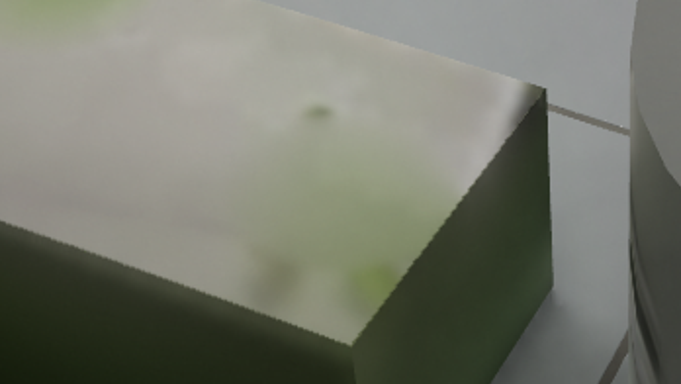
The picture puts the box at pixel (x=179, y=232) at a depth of 53 cm.
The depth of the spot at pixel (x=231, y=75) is 58 cm.
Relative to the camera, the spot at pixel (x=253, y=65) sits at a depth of 58 cm.
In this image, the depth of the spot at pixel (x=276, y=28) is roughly 59 cm.
